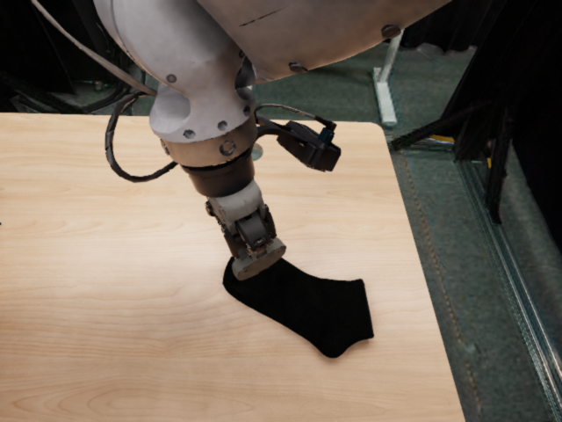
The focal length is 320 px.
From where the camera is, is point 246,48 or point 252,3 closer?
point 252,3

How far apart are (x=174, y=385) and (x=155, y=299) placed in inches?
4.06

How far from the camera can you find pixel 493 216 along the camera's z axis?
1.22 metres

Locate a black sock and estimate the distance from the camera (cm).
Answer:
(281, 290), 40.4 cm

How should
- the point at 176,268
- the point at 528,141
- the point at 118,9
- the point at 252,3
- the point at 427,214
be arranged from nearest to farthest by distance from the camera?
the point at 252,3
the point at 118,9
the point at 176,268
the point at 427,214
the point at 528,141

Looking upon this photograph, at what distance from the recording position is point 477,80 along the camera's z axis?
131.7cm

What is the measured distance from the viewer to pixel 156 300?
0.39 metres

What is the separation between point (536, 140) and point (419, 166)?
52.0 centimetres

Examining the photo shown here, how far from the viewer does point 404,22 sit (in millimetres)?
127

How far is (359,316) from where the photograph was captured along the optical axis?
37.1 cm

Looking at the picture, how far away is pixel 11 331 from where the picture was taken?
367 mm

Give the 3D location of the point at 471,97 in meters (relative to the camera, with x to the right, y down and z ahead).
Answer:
(0.832, -0.497, 1.378)

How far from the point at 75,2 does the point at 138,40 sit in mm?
1609

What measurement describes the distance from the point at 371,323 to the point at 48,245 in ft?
1.44

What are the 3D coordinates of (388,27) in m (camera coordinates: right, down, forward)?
(0.044, -0.074, 0.127)

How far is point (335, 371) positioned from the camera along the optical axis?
357 millimetres

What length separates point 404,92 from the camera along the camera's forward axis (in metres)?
1.75

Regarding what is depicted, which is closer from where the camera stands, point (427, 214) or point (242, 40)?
point (242, 40)
